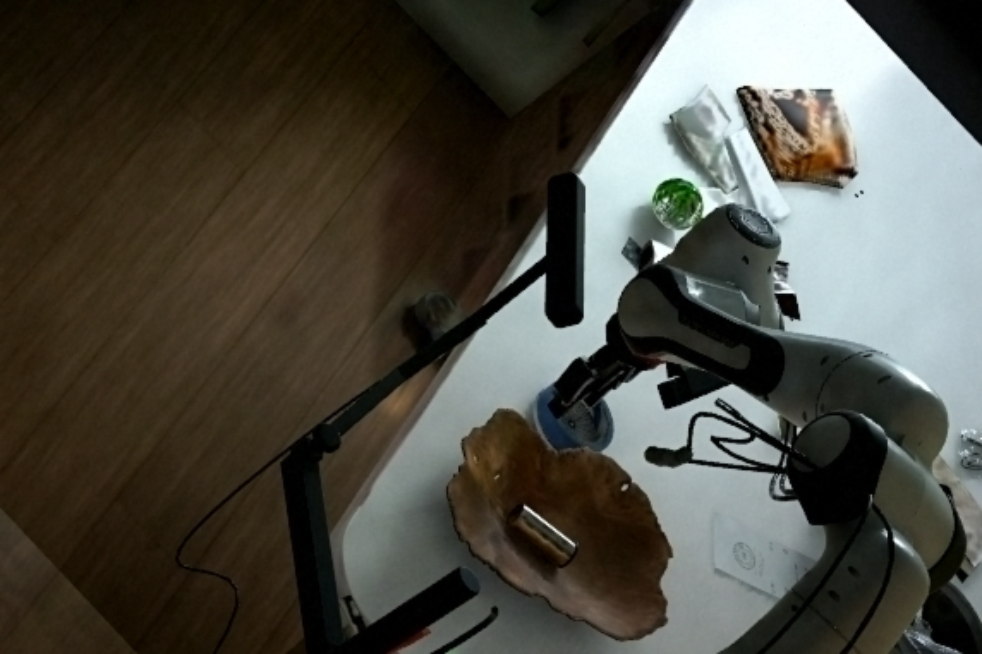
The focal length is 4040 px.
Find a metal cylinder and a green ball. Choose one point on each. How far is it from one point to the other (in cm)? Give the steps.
Metal cylinder: at (569, 550), depth ≈ 445.6 cm
Green ball: at (678, 201), depth ≈ 488.2 cm
Offset in the image plane ≈ 41.8 cm
Depth offset = 488.2 - 445.6 = 42.6 cm
Total distance = sqrt(offset in the image plane^2 + depth offset^2) = sqrt(41.8^2 + 42.6^2) = 59.7 cm
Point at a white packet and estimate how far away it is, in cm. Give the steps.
Position in the image: (764, 194)
Opposite edges: (732, 134), (779, 221)
Apparent size = sqrt((779 - 732)^2 + (221 - 134)^2) = 99 px
True size ≈ 12.5 cm
Depth = focal length * true size / apparent size = 4040 * 12.5 / 99 = 510.1 cm
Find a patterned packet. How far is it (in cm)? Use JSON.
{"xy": [807, 153], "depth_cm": 515.3}
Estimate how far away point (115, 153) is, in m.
5.439
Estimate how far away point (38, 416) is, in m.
5.116
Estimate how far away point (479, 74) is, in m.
6.019
